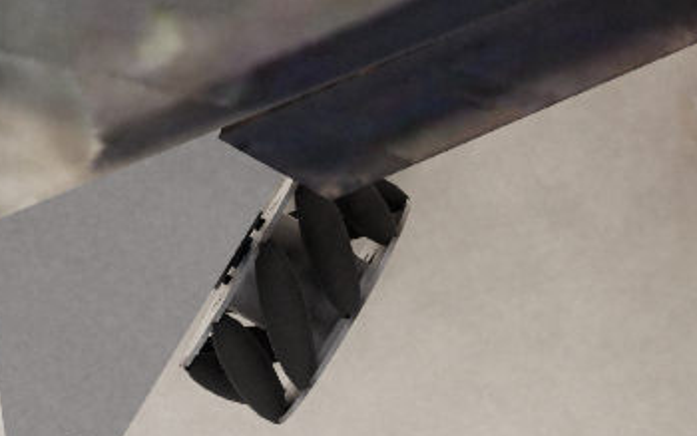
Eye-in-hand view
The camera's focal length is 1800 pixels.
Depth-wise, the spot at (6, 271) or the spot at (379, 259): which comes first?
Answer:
Measured from the camera, the closer of the spot at (6, 271) and the spot at (379, 259) is the spot at (6, 271).
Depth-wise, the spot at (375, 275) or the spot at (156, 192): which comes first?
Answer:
Measured from the camera, the closer of the spot at (375, 275) and the spot at (156, 192) is the spot at (156, 192).
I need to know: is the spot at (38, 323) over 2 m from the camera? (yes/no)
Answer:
No.
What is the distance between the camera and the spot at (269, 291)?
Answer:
Relative to the camera, the spot at (269, 291) sits at a depth of 1.116 m.
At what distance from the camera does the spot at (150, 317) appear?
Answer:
The camera sees the spot at (150, 317) at a depth of 0.985 m.
